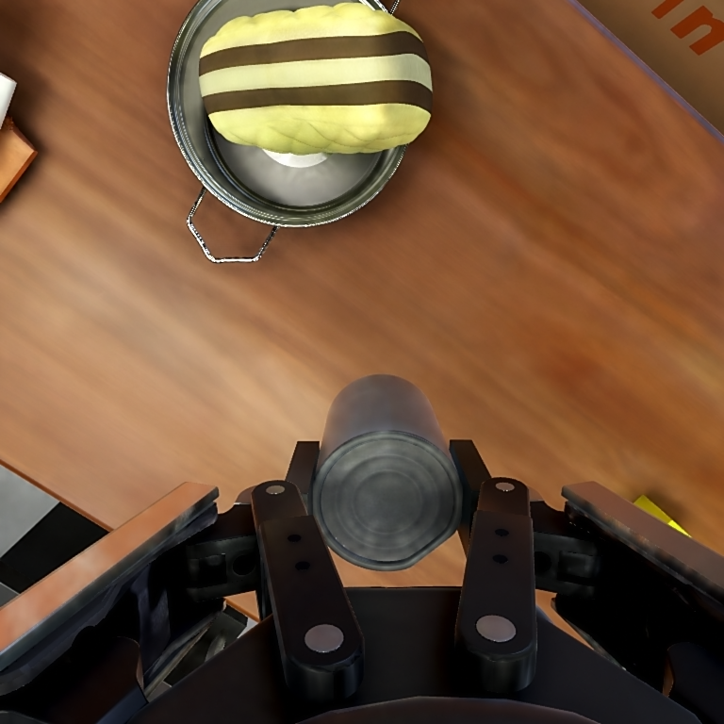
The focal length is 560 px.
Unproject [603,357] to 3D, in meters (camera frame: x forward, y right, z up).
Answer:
(0.284, 0.123, 0.002)

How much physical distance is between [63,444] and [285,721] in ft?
0.829

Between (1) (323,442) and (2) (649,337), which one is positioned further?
(2) (649,337)

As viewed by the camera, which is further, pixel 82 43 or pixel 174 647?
pixel 82 43

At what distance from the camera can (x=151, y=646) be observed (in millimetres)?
114

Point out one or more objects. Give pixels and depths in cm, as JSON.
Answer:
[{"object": "yellow striped toy", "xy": [314, 93], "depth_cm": 18.8}, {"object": "grey cylinder", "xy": [373, 490], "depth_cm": 15.6}]

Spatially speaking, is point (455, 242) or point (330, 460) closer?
point (330, 460)

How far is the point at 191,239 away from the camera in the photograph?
0.871 ft

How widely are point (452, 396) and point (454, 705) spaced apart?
0.795 ft

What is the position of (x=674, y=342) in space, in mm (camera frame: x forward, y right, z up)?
(283, 159, 10)

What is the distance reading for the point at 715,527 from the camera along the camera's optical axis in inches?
12.08

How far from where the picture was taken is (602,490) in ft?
0.428

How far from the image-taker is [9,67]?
24.7cm

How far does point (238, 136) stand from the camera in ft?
0.707

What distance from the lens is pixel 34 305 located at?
0.270 metres

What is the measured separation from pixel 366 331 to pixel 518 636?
0.679ft

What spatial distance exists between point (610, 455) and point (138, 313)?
25.3 centimetres

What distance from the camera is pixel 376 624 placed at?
9.6 cm
